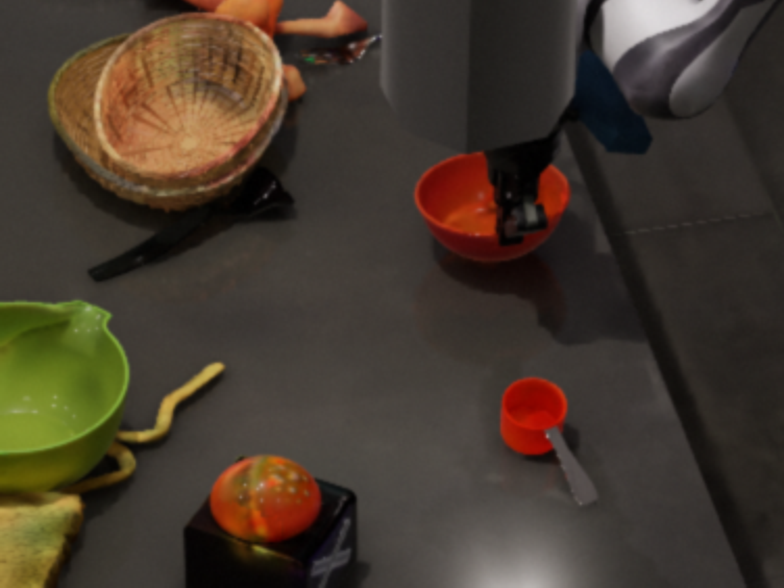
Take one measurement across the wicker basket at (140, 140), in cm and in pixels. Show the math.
Real size: about 16.6 cm
Edges: (94, 101), (277, 101)
Size in the image = 277 - 94 = 183 px
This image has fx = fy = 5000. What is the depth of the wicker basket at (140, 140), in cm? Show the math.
Distance from the camera = focal length * real size / size in the image = 5000 * 16.6 / 183 = 453.6 cm
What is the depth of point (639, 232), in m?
5.92
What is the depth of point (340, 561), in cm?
412.2
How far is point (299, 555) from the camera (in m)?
4.05
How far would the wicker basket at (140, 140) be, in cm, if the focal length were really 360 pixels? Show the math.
Distance from the camera = focal length * real size / size in the image = 360 * 16.6 / 183 = 32.7 cm
